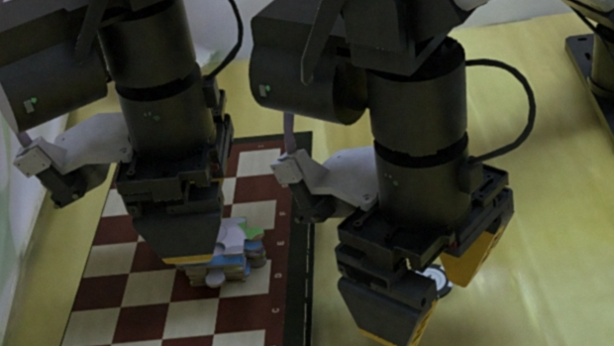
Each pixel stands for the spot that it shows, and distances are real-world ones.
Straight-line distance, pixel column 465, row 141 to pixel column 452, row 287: 20.7 centimeters.
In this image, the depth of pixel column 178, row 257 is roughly 67.1 centimeters.
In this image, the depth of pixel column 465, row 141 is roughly 57.1 centimeters.
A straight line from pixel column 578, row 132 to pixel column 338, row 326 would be 32.0 centimeters long.
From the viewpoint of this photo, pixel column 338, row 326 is 73.2 centimeters away.
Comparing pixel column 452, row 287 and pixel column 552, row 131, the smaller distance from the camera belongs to pixel column 452, row 287.
